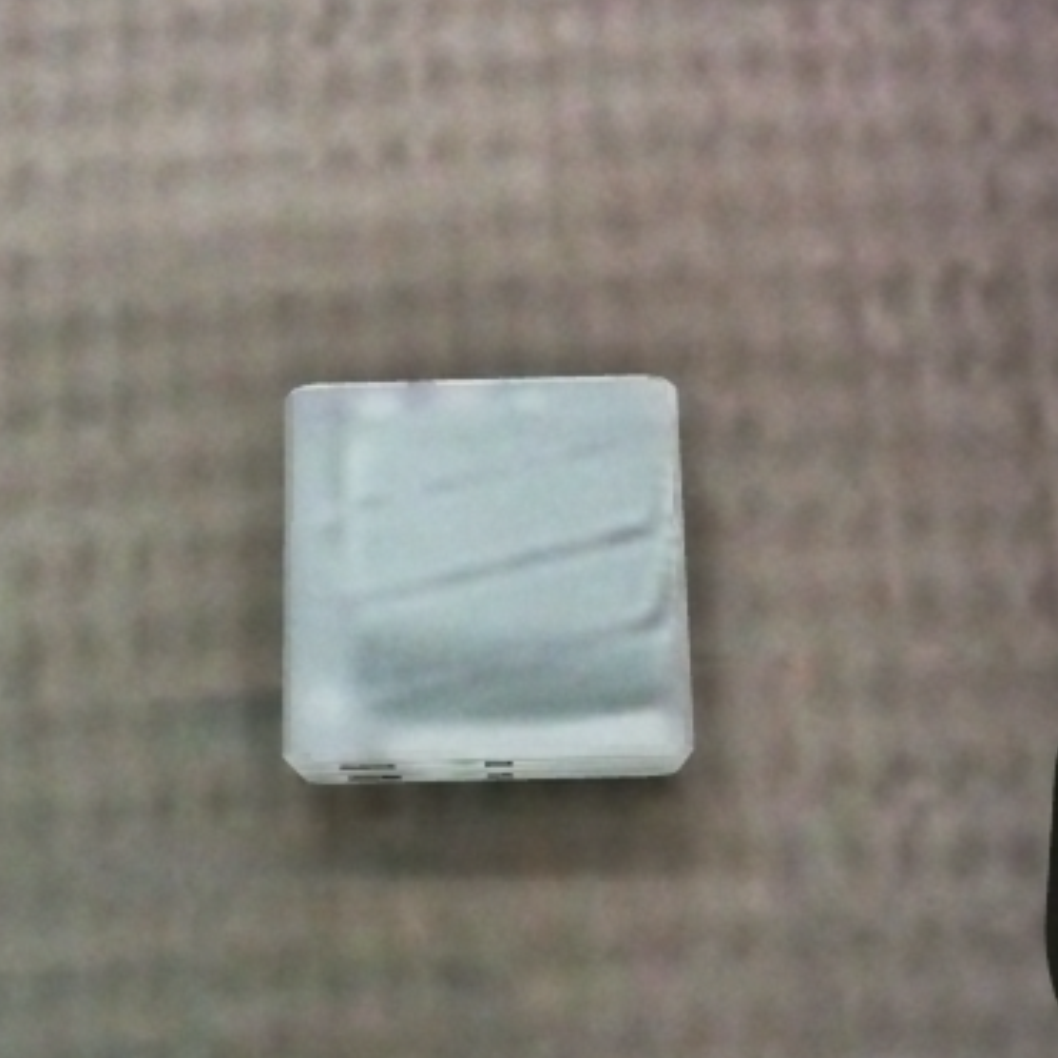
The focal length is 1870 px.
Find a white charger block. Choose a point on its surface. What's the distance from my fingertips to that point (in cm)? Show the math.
Where the fingertips would meet: at (503, 829), depth ~ 15.2 cm
White charger block: at (420, 614), depth ~ 23.6 cm
Forward = object depth - fingertip depth = 23.6 - 15.2 = 8.4 cm
Right of the fingertips ~ -0.9 cm
Down from the fingertips ~ -1.4 cm
Straight-line distance = sqrt(forward**2 + right**2 + down**2) = sqrt(8.4**2 + (-0.9)**2 + (-1.4)**2) = 8.6 cm
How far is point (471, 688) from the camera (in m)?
0.234
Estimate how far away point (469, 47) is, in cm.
28.4
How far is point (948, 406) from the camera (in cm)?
26.9
